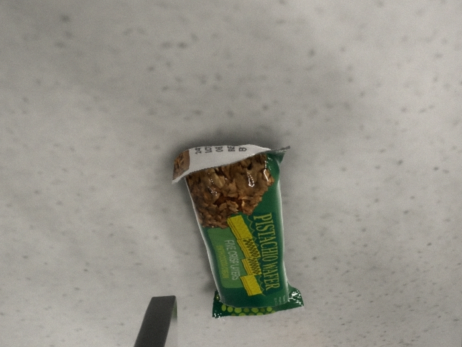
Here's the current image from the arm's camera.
### What's the depth of the green packet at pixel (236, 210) in this frame?
(A) 157 mm (B) 242 mm
B

### Still short of the spot at pixel (416, 45) after the jaws advance 30 mm straight ahead?
(A) No (B) Yes
B

### Could you work out how far sideways the hand needs to shift to line up with the green packet?
(A) left by 23 mm (B) right by 23 mm
A

### Is moving up or moving down in the wrist cam view what aims the gripper at the spot at pixel (416, 45)?
(A) down (B) up
B

### Which way must you shift to be aligned with the spot at pixel (239, 152): left or right?
(A) right (B) left
B

### What direction, left or right, puts the gripper in line with the spot at pixel (416, 45)?
(A) left (B) right
B

